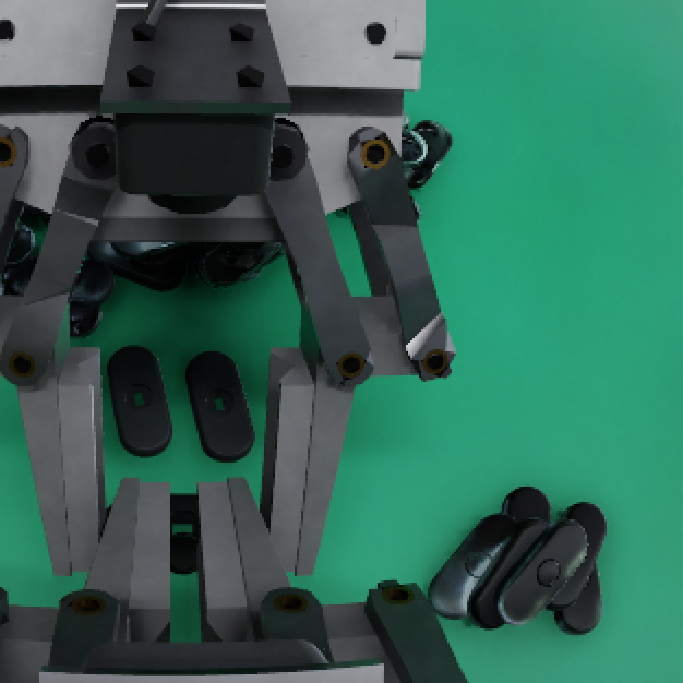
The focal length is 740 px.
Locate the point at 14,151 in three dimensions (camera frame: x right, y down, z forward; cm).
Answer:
(-6.2, -3.6, 12.7)

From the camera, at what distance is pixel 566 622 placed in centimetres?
26.8

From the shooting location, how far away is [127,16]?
115mm

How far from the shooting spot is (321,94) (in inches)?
5.55

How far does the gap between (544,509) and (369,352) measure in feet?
0.51

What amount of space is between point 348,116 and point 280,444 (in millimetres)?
76

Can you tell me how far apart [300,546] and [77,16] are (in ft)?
0.44

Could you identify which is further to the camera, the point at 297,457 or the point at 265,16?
the point at 297,457

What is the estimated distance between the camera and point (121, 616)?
0.12 metres

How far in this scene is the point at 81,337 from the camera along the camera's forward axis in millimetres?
278

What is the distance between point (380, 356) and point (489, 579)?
13.1 cm

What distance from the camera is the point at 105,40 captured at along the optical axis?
120 mm

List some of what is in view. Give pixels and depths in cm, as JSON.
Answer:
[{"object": "black oval cover", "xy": [134, 422], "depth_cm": 26.7}]

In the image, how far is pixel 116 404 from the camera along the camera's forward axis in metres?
0.27

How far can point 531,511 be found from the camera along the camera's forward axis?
0.28m

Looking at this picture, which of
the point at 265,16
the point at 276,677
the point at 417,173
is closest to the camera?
the point at 276,677

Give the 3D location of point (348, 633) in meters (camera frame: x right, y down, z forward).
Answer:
(0.003, 0.051, 0.125)
